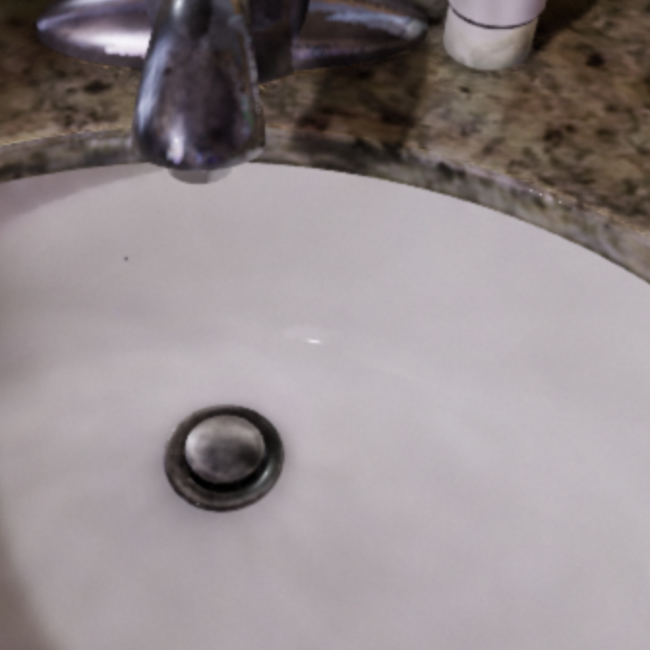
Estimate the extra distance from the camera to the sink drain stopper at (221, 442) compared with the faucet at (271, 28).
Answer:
0.081 m.
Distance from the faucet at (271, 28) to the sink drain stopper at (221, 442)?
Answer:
0.190 m.
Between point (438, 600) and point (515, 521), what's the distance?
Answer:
0.050 m.
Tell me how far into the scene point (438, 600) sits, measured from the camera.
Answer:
0.444 m.
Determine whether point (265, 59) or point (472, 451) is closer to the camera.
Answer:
Point (265, 59).
